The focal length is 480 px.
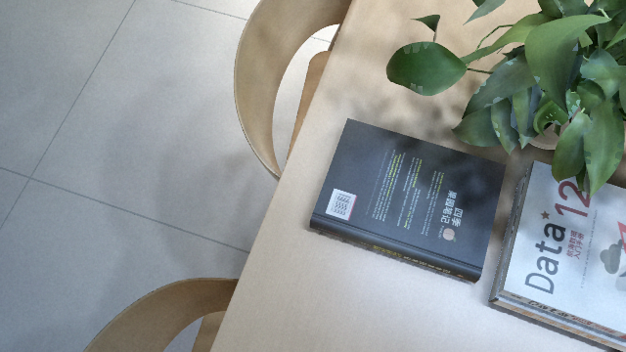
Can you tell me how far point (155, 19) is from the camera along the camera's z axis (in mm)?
1794

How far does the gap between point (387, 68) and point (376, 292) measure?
0.313 meters

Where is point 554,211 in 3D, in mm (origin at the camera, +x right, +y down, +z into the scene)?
(323, 48, 650)

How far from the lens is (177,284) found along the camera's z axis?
27.87 inches

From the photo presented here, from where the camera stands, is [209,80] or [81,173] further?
[209,80]

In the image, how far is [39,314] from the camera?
55.68 inches

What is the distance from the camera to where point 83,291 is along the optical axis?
4.706 feet

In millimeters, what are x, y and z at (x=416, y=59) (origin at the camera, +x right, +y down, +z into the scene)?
(132, -150, 622)

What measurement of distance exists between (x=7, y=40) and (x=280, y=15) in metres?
1.370

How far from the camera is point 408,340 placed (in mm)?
647

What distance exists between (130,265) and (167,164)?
33.6cm

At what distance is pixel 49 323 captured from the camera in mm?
1404

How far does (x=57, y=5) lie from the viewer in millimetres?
1831

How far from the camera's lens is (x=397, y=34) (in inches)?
32.59

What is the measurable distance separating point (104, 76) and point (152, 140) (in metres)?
0.321

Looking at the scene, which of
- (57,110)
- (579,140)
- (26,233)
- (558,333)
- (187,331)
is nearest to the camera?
(579,140)
